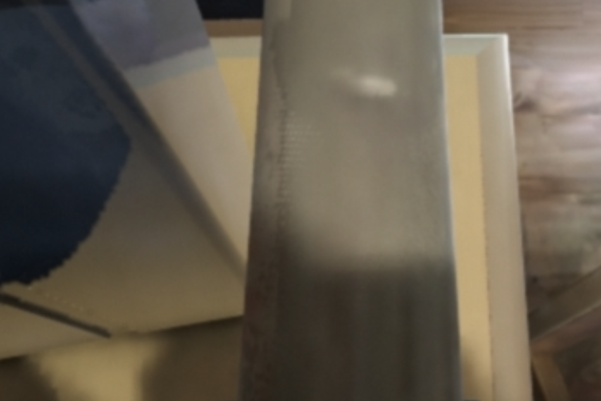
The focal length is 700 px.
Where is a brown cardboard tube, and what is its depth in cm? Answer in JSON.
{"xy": [341, 210], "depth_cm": 14.3}
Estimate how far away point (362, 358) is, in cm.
13.3
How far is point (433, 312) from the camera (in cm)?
14.2
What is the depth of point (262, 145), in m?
0.16
